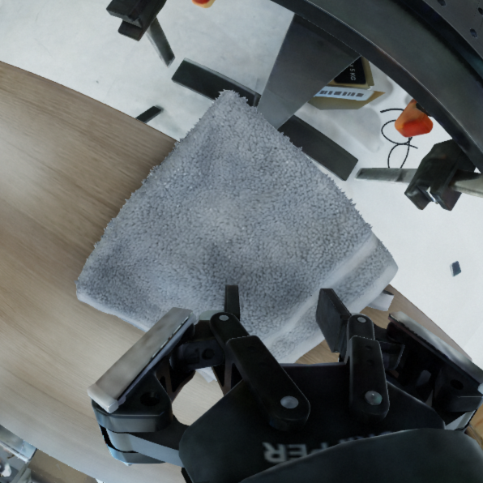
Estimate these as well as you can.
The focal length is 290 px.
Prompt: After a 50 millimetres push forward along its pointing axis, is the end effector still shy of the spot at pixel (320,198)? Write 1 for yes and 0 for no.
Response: 0

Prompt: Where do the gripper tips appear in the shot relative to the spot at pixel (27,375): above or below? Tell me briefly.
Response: In the shot, the gripper tips are above the spot at pixel (27,375).

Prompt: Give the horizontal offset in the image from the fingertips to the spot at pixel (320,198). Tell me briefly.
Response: Estimate: 30 millimetres to the right.

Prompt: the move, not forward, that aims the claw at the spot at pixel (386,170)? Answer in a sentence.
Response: The move is 130 millimetres to the right and 83 millimetres up.

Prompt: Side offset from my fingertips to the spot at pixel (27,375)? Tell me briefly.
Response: Something like 254 millimetres to the left.

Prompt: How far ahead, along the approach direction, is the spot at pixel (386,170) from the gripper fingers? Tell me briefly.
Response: Something like 119 millimetres.

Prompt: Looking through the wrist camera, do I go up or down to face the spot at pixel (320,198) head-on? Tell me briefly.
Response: Nudge it up.

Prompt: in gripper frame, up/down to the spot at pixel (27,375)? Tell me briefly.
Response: Roughly 123 millimetres down.

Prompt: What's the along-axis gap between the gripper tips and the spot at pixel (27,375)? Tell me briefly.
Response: Approx. 44 millimetres.

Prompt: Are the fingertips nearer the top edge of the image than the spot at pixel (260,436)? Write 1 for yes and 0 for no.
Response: 1.

